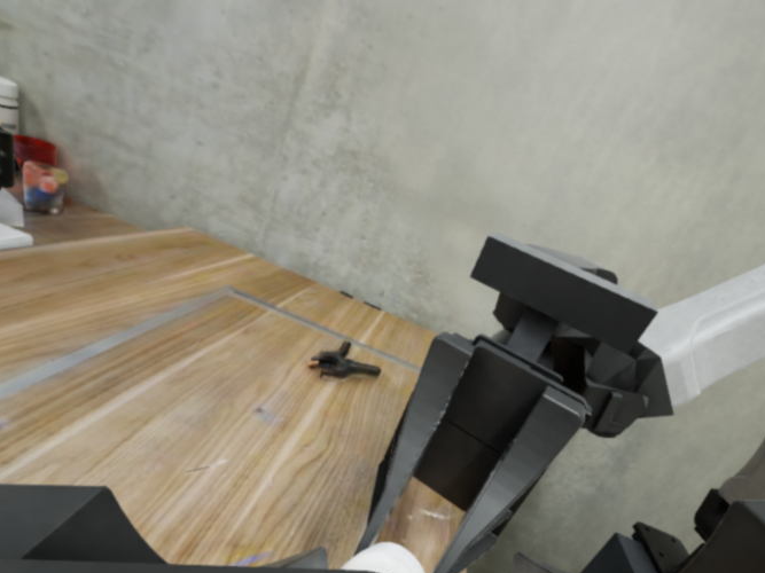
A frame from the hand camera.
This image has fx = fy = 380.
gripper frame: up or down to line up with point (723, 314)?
up
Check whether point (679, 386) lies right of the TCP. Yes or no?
yes
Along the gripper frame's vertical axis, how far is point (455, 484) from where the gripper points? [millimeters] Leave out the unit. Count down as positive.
35
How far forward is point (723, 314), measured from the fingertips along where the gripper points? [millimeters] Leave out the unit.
169
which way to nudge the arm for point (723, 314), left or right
right
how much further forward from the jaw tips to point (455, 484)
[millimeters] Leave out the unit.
81
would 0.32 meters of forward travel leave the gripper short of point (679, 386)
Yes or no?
no
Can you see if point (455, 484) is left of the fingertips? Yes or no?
no
